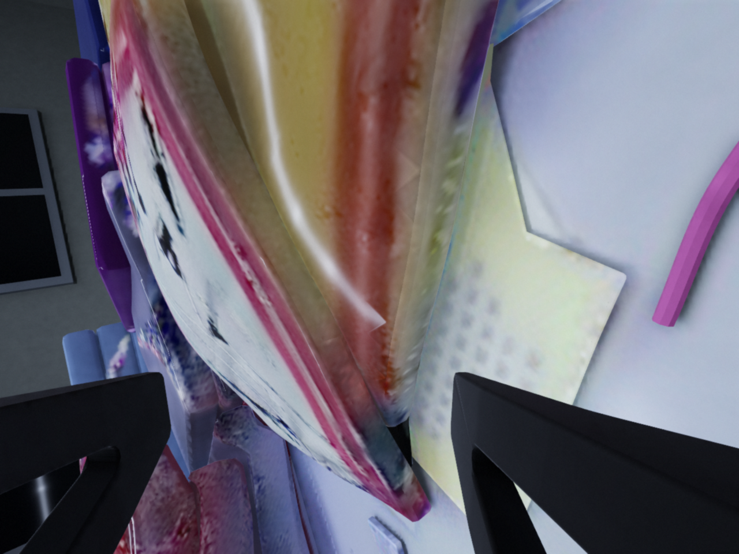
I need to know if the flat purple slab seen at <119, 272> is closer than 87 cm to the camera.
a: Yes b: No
a
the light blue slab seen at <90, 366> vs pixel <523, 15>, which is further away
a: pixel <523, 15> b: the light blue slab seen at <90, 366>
b
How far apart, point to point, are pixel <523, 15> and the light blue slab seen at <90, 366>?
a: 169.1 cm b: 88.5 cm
b
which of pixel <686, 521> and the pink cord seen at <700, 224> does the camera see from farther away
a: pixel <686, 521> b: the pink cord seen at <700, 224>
b
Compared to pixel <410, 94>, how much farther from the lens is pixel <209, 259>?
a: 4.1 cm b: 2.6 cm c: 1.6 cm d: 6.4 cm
d
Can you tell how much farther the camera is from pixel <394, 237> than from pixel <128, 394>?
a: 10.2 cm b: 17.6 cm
a
